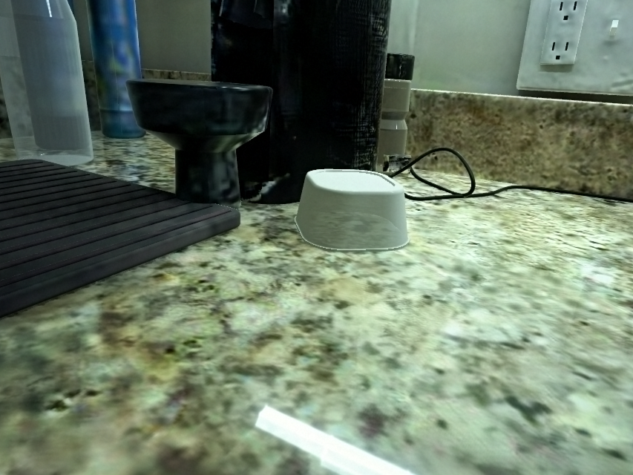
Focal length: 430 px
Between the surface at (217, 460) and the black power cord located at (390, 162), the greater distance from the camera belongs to the black power cord located at (390, 162).
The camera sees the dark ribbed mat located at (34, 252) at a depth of 0.241m.
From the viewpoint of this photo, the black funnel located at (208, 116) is 0.297m away.
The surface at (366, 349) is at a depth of 0.190m.
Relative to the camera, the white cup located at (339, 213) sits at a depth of 0.289m.
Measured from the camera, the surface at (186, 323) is 0.202m away.
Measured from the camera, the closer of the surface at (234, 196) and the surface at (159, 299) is the surface at (159, 299).
